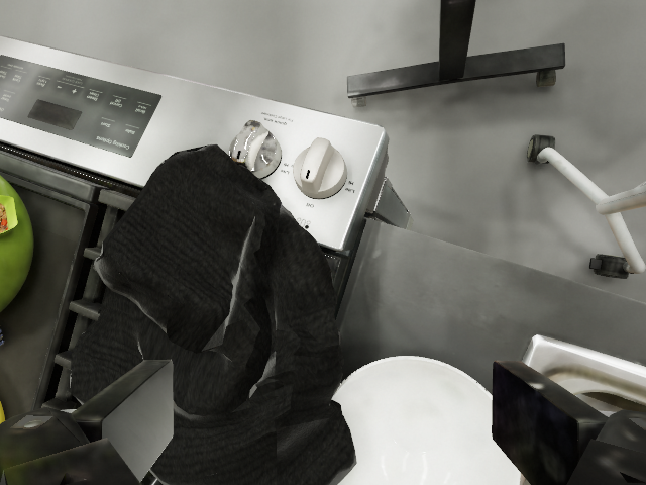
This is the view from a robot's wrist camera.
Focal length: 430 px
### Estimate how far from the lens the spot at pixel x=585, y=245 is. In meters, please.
about 1.184 metres

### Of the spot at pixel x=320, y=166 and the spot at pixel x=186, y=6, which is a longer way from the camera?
the spot at pixel x=186, y=6

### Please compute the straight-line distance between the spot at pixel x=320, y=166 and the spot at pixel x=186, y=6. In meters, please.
about 1.440 metres

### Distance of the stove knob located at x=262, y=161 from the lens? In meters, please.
about 0.412 metres

